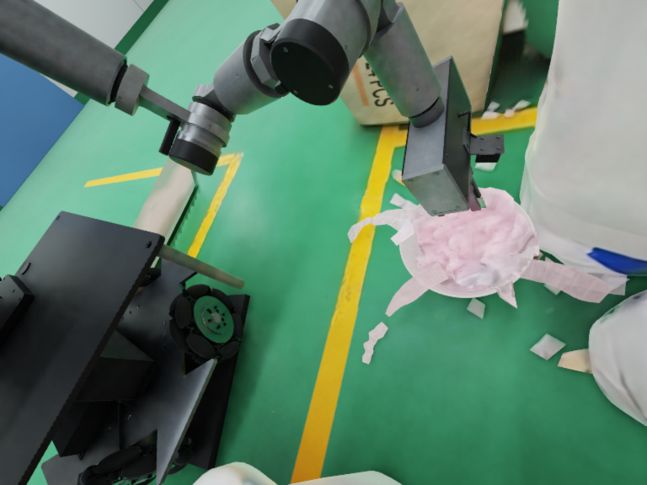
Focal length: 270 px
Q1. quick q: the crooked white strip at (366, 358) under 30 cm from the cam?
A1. Nope.

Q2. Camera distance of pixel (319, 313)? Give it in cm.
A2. Around 57.7 cm.

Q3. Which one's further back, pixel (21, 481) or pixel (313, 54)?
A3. Pixel (21, 481).

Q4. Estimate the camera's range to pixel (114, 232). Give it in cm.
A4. Around 44.4 cm.

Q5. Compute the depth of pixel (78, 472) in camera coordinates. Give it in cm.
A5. Around 50.0 cm.

